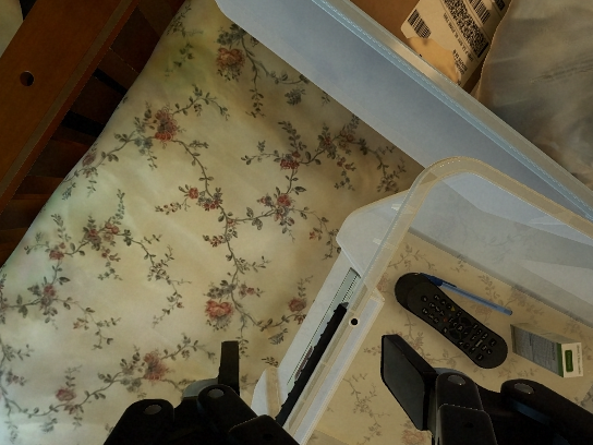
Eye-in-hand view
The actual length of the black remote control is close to 19.8 cm.
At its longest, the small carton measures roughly 9.6 cm.
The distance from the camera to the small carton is 47.7 cm.
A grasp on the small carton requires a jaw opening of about 4.8 cm.
